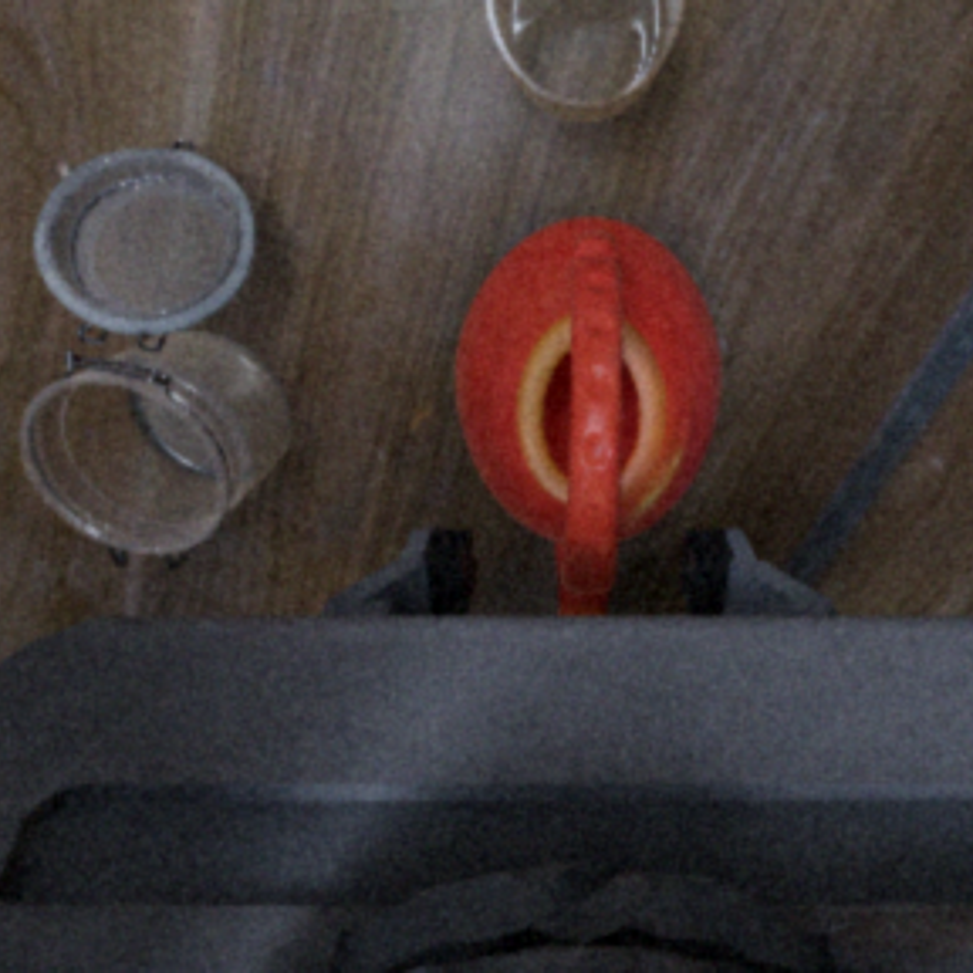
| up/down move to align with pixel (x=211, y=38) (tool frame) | up 13 cm |
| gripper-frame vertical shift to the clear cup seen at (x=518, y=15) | up 14 cm |
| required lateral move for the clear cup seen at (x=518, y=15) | left |
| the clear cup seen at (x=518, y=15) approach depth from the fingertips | 16 cm |
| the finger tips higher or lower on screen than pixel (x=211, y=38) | lower |
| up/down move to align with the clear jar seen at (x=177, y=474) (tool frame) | down 6 cm |
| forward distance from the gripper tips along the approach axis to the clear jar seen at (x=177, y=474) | 16 cm |
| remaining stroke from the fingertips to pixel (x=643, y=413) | 8 cm |
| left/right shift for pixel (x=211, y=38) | left 15 cm |
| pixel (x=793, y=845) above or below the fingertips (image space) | below |
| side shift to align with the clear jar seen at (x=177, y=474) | left 21 cm |
